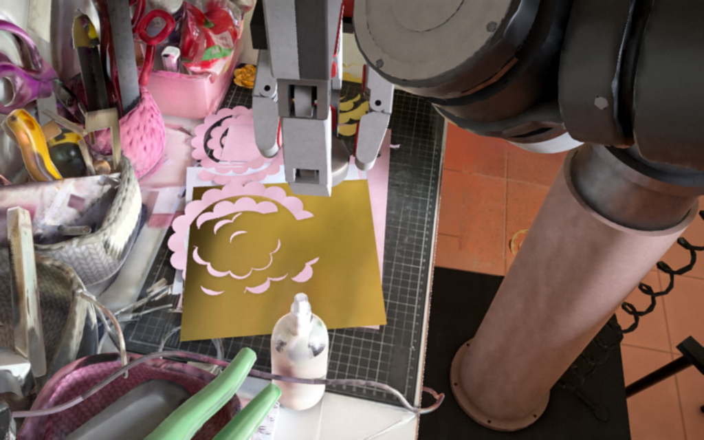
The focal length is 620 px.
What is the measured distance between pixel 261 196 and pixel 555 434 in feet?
2.474

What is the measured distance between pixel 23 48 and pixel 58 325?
291 mm

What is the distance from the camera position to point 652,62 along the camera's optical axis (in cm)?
20.8

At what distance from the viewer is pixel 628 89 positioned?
230mm

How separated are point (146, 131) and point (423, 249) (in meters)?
0.356

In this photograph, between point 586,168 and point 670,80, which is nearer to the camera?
point 670,80

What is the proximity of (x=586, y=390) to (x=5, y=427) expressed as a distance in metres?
1.042

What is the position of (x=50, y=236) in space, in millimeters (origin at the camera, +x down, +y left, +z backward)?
(17, 302, -625)

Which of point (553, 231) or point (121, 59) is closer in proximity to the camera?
point (121, 59)

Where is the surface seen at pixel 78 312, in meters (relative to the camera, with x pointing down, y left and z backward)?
(0.082, 0.243, -0.553)

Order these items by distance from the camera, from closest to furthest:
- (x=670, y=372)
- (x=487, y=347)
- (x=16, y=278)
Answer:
(x=16, y=278) < (x=487, y=347) < (x=670, y=372)

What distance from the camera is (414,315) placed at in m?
0.677

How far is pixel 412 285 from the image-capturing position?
0.700m

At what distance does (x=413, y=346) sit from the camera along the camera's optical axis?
2.149ft

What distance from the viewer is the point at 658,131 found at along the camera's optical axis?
218 mm

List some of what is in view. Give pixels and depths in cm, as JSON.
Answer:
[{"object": "gold sheet", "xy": [346, 256], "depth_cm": 71.2}, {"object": "pink spiral paper flower", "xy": [253, 187], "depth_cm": 75.9}, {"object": "white paper sheet", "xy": [192, 172], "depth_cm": 77.1}, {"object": "flat slab", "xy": [29, 322], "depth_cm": 51.9}]

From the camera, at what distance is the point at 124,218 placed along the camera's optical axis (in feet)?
2.134

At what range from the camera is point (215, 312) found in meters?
0.657
